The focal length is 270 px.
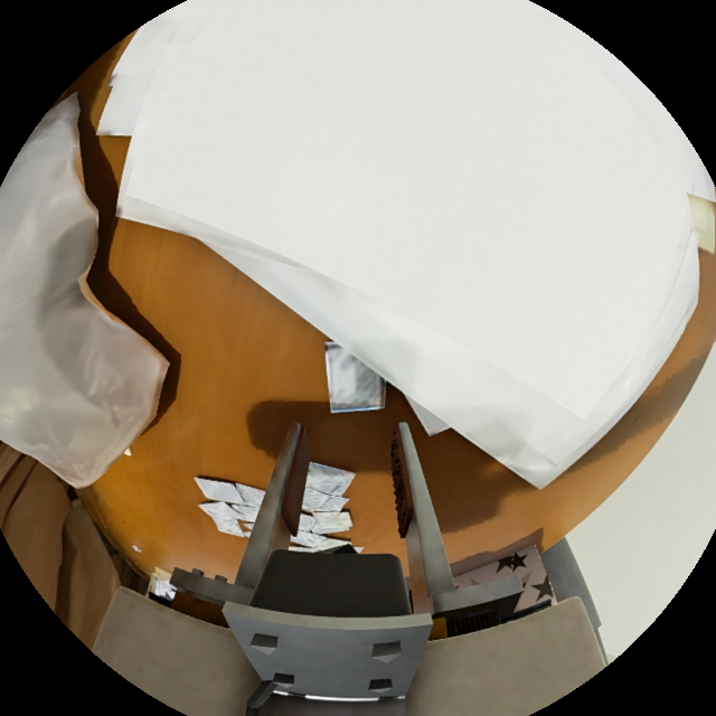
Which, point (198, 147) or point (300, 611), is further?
point (198, 147)

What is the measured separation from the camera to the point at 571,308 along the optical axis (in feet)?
0.332

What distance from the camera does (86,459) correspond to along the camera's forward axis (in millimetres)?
101

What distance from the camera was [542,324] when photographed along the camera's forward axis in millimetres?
106

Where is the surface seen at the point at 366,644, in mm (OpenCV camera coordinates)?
(1, 38, 22)

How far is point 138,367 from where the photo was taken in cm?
11.3

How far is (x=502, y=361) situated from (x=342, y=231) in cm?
9.1

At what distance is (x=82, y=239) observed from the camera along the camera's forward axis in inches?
3.18

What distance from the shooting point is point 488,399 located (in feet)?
0.441

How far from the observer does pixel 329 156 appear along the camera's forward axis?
0.256ft

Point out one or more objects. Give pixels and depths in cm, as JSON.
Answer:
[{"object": "white paper sheets", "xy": [451, 175], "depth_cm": 8.0}]

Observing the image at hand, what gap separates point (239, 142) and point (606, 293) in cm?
18.0

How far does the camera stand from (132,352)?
11.0cm

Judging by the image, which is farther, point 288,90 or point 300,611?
point 288,90

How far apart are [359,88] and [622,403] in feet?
0.856

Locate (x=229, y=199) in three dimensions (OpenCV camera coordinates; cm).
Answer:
(-4.9, -6.1, 8.5)

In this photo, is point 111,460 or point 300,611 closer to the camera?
point 300,611

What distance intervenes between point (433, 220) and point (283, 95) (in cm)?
7.6
